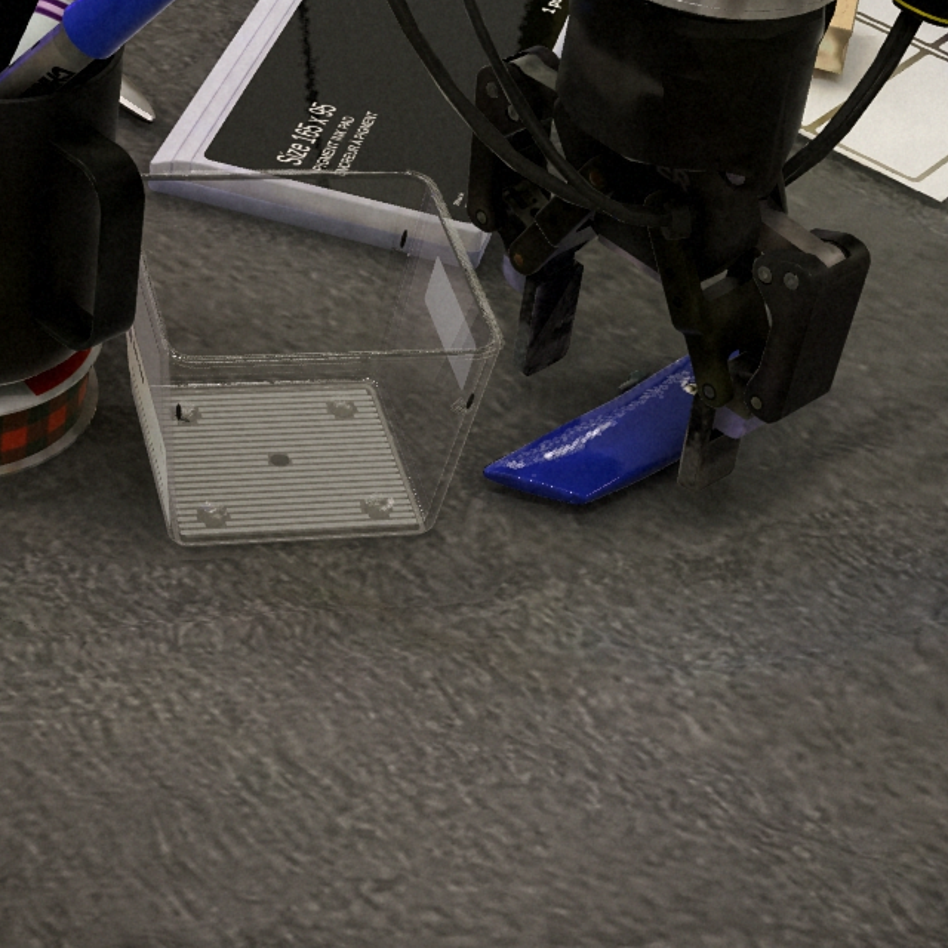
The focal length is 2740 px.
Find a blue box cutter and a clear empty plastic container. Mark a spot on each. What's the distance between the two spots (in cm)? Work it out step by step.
Blue box cutter: pixel (616, 461), depth ≈ 87.4 cm
Clear empty plastic container: pixel (357, 388), depth ≈ 78.9 cm
Offset across the image ≈ 7.9 cm
Depth offset = 87.4 − 78.9 = 8.5 cm
Straight-line distance = √(offset across the image² + depth offset²) = √(7.9² + 8.5²) = 11.6 cm
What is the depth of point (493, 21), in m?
1.087
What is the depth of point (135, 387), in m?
0.854
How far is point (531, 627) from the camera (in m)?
0.817
